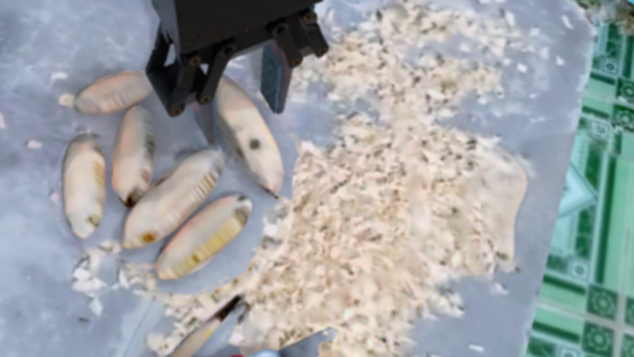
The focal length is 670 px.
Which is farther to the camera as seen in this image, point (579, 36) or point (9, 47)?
point (579, 36)

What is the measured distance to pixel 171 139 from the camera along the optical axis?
19.92 inches

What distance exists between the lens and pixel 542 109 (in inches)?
21.93

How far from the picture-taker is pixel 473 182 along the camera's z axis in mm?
506

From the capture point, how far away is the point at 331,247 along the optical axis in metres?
0.472

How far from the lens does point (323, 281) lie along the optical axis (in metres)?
0.459

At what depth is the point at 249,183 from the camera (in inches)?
19.57

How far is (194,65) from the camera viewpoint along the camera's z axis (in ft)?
1.285

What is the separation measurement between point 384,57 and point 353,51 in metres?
0.026

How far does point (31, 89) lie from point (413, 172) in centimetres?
29.4

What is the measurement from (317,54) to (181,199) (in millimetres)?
134

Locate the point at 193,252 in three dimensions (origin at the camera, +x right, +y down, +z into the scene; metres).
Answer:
(-0.082, 0.049, 0.444)

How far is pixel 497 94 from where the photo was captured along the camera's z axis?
559mm

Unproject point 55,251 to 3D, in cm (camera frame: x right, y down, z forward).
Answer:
(-17.8, 5.0, 45.8)

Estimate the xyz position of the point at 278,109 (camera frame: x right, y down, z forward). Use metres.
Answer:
(-0.029, -0.051, 0.504)

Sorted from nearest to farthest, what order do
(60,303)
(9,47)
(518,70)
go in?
(60,303)
(9,47)
(518,70)

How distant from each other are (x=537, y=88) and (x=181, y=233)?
12.58 inches

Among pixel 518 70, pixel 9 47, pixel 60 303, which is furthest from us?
pixel 518 70

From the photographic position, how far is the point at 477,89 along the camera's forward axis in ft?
1.833

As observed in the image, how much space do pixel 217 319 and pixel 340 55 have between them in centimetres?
24.2

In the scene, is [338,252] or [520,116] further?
[520,116]

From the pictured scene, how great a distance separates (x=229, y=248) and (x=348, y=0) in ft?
0.815

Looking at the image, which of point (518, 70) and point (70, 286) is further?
point (518, 70)
